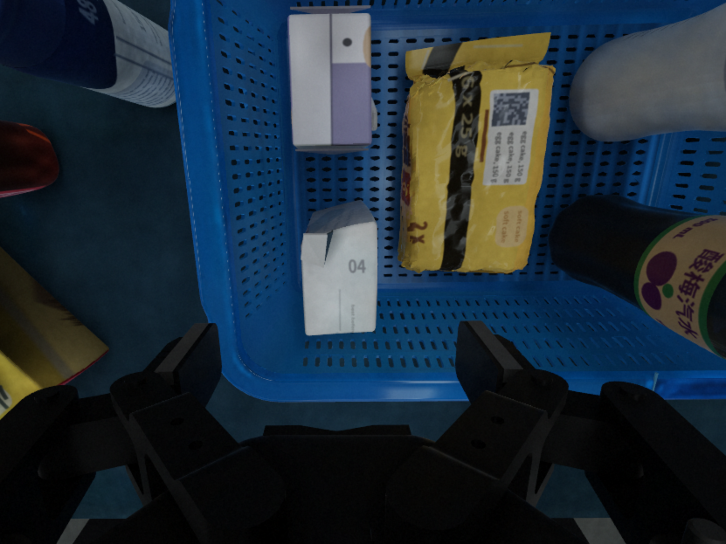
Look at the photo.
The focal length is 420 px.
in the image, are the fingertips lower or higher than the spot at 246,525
higher
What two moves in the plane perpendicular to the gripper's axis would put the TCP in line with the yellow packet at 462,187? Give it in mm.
78 right, 45 up
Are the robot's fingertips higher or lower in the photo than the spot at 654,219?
lower
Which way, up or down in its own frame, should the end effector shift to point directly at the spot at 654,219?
up
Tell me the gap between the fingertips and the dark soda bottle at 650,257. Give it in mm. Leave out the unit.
173
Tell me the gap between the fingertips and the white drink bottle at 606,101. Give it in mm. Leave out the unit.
234
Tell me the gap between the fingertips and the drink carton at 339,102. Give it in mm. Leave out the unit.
129
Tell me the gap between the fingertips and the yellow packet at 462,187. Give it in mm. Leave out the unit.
158
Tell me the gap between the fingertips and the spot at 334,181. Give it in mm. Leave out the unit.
187
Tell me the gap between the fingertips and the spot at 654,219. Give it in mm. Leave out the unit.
198
